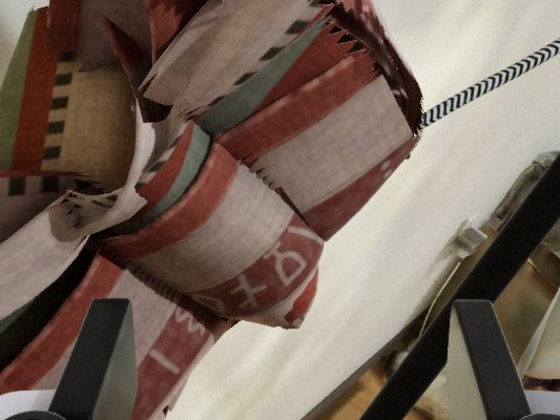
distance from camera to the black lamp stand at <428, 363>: 47 cm
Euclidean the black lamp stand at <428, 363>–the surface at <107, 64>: 24 cm
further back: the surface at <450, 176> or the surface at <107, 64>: The surface at <450, 176>
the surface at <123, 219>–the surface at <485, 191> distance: 188 cm
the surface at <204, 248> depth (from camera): 28 cm
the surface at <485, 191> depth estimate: 207 cm
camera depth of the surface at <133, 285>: 29 cm
